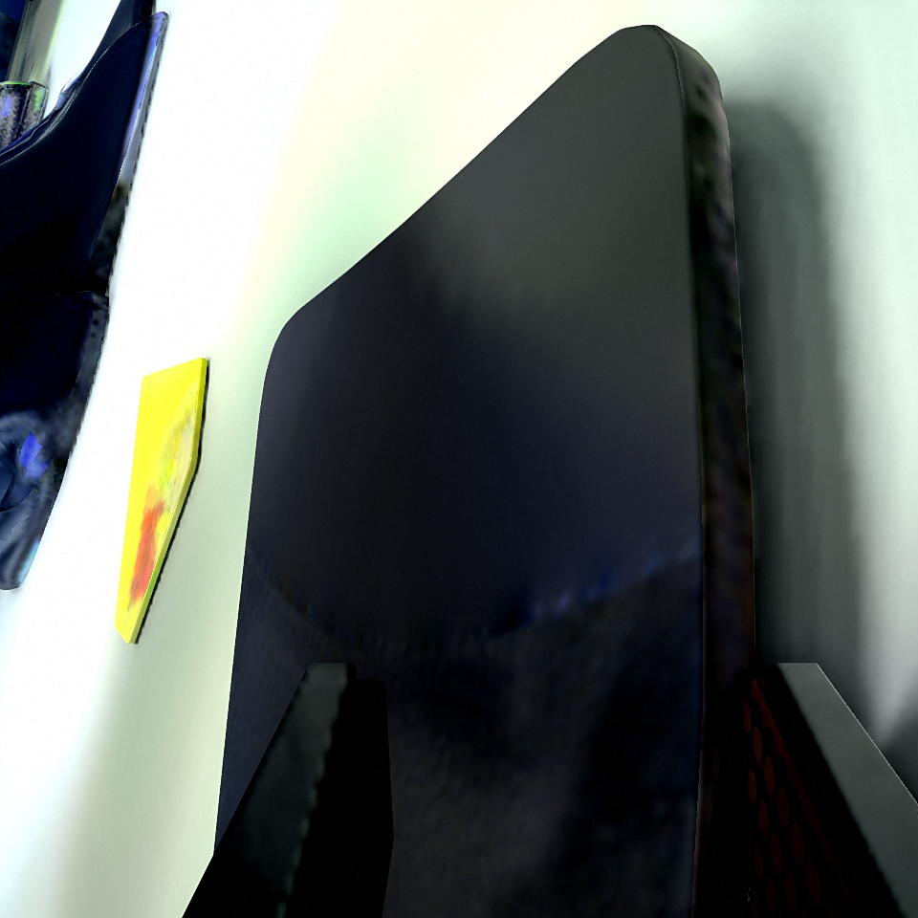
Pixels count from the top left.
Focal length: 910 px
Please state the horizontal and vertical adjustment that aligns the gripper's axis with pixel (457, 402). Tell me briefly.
Jog 13 millimetres to the left and 19 millimetres up.
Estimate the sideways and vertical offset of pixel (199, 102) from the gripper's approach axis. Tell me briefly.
Move 134 millimetres to the left and 65 millimetres up.
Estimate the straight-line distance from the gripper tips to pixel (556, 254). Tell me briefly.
About 68 millimetres from pixel (556, 254).
